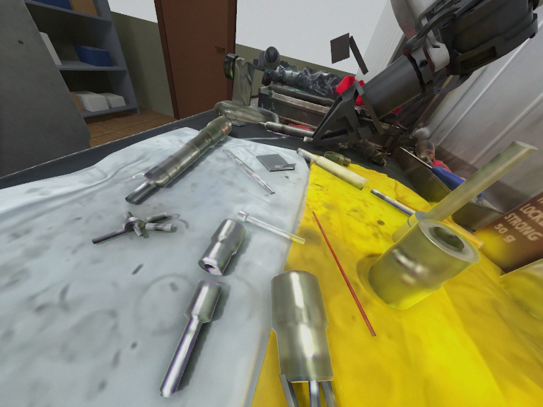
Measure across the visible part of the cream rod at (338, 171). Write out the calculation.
Actual size ≈ 11.8 cm
Endpoints: (296, 151), (366, 185)
Apparent size = √((366 - 296)² + (185 - 151)²) = 78 px
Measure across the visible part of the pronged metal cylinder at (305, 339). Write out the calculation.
Actual size ≈ 2.3 cm
Endpoints: (277, 342), (327, 337)
Apparent size = √((327 - 277)² + (342 - 337)²) = 50 px
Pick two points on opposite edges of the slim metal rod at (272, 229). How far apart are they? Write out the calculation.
Actual size ≈ 6.1 cm
Endpoints: (237, 213), (303, 244)
Apparent size = √((303 - 237)² + (244 - 213)²) = 73 px
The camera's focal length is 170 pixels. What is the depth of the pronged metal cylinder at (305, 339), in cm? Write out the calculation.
Distance = focal length · actual size / apparent size = 170 · 2.3 / 50 = 7.8 cm
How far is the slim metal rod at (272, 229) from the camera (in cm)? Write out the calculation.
Distance = focal length · actual size / apparent size = 170 · 6.1 / 73 = 14.2 cm
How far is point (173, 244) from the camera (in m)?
0.118
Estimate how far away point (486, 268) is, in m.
0.163
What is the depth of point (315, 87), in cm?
44.4
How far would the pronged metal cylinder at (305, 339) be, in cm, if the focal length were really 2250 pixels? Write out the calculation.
Distance = focal length · actual size / apparent size = 2250 · 2.3 / 50 = 103.5 cm
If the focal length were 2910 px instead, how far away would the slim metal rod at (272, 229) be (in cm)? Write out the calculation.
Distance = focal length · actual size / apparent size = 2910 · 6.1 / 73 = 243.2 cm
